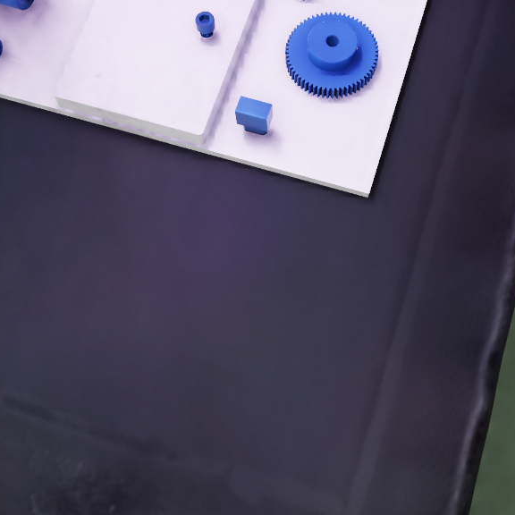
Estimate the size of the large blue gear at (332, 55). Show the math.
Real size: about 6.2 cm
Opposite edges: (285, 55), (377, 55)
Size in the image = 377 - 285 = 92 px
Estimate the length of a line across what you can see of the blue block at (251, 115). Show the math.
Real size: about 2.3 cm
Opposite edges: (235, 111), (270, 120)
Size in the image = sqrt((270 - 235)^2 + (120 - 111)^2) = 36 px
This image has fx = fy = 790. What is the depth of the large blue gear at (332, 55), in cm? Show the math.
Depth = focal length * real size / size in the image = 790 * 6.2 / 92 = 53.2 cm
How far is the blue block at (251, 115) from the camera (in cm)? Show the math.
Depth = focal length * real size / size in the image = 790 * 2.3 / 36 = 50.5 cm
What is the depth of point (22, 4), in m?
0.547
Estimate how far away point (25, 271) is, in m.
0.497
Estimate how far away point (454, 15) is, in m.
0.552
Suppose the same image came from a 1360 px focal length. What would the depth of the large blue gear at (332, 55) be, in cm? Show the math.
Depth = focal length * real size / size in the image = 1360 * 6.2 / 92 = 91.7 cm
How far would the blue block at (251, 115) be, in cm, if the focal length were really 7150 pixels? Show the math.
Depth = focal length * real size / size in the image = 7150 * 2.3 / 36 = 456.8 cm
